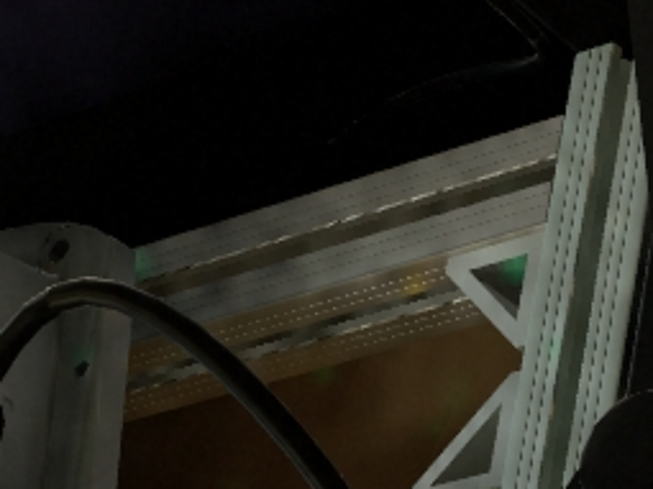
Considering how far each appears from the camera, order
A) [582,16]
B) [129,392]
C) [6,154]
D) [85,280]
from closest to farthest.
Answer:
[85,280] < [582,16] < [129,392] < [6,154]

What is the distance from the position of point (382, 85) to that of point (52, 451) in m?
0.17

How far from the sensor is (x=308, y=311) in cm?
129.7

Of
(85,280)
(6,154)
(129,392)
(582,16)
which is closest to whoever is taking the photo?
(85,280)

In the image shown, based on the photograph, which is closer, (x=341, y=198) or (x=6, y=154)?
(x=341, y=198)

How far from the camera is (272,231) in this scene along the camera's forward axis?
4.311 feet

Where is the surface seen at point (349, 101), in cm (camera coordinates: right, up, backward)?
(0.7, 4.5, -137.1)

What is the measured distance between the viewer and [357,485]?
4.232 feet

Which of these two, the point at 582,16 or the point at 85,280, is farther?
the point at 582,16

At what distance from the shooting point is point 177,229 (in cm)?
139.8

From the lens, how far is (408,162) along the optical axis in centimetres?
133.4

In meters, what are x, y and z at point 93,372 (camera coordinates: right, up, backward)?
(-0.070, -0.038, -1.292)

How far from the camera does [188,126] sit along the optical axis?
4.670ft

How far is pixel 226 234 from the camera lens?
4.361 ft

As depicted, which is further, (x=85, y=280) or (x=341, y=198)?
(x=341, y=198)

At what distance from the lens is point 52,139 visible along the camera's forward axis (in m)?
1.47

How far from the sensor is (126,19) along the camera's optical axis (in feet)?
4.63

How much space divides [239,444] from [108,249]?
0.07 metres

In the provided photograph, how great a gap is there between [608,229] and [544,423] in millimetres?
61

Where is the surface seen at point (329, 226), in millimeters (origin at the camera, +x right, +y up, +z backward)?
(1, 5, -1297)

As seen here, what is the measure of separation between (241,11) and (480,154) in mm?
159

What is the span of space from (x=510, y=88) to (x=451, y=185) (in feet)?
0.21

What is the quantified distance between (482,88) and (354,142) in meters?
0.05
